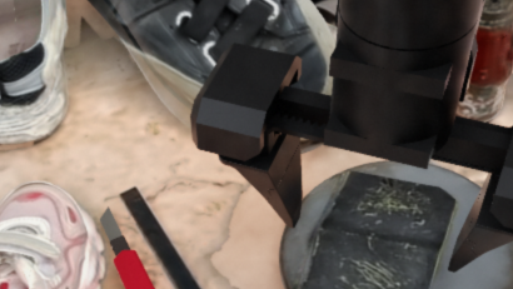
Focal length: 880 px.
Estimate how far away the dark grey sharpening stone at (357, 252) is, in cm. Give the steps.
True span ≈ 7.0 cm
Edge pixels: (314, 238), (434, 278)
Apparent span = √((434 - 314)² + (278 - 238)²) = 126 px
Depth = focal length × true span / apparent span = 880 × 7.0 / 126 = 48.9 cm
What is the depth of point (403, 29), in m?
0.35
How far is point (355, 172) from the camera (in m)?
0.53
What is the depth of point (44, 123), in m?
0.61
